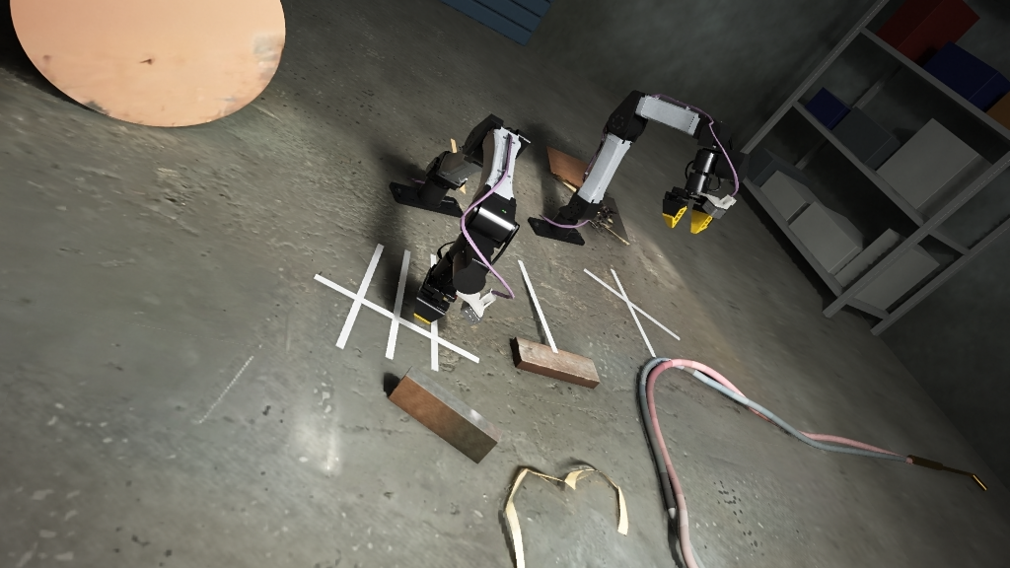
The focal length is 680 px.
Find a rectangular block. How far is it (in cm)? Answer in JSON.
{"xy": [430, 400], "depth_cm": 112.4}
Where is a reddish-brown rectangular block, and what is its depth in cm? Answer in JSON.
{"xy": [540, 355], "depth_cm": 144.7}
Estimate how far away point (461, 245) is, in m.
1.195
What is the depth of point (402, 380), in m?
1.121
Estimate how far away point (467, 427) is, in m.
1.127
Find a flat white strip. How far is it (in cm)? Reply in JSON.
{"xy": [447, 344], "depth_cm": 133.5}
